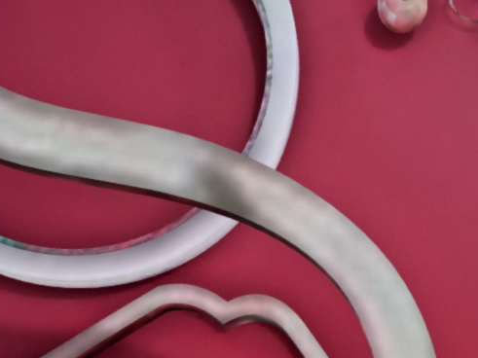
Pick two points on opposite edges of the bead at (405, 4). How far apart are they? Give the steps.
Physical size ~ 1.0 cm
Endpoints: (377, 4), (427, 4)
Size in pixels = 427 - 377 = 50 px
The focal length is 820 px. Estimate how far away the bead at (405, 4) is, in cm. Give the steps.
Distance from the camera = focal length * physical size / size in pixels = 820 * 1.0 / 50 = 16.4 cm
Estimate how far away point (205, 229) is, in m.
0.161
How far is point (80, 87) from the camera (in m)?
0.174
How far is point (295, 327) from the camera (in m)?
0.160
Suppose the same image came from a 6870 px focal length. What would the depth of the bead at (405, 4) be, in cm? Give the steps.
Distance from the camera = focal length * physical size / size in pixels = 6870 * 1.0 / 50 = 137.4 cm
